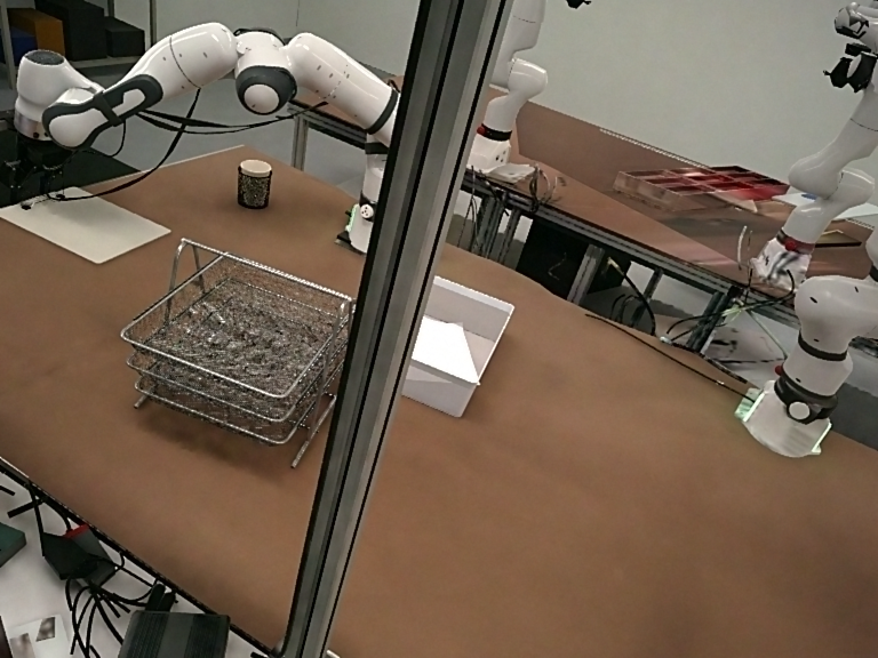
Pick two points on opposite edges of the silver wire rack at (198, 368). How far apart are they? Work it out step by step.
Physical span ~ 31.0 cm
Edge pixels: (140, 313), (330, 385)
Span in the image = sqrt((330 - 140)**2 + (385 - 313)**2) = 203 px
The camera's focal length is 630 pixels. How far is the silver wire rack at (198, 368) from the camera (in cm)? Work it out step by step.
Distance from the camera = focal length * physical span / span in the image = 630 * 31.0 / 203 = 96.2 cm
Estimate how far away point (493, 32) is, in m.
0.386
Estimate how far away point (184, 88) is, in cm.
131.5
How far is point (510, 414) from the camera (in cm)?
128.0
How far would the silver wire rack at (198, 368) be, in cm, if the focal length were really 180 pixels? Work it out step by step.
Distance from the camera = focal length * physical span / span in the image = 180 * 31.0 / 203 = 27.5 cm
